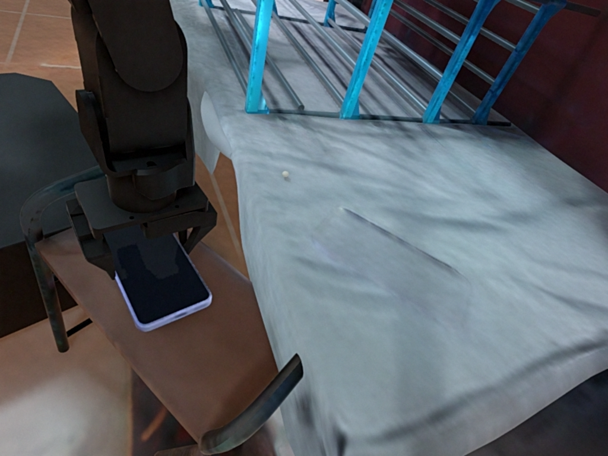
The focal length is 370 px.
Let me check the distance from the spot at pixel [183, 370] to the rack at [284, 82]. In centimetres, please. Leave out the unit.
54.3
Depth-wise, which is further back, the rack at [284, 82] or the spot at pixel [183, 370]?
rack at [284, 82]
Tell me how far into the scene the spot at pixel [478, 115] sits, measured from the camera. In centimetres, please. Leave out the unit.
79.4
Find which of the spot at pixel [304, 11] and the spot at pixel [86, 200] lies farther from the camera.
spot at pixel [304, 11]
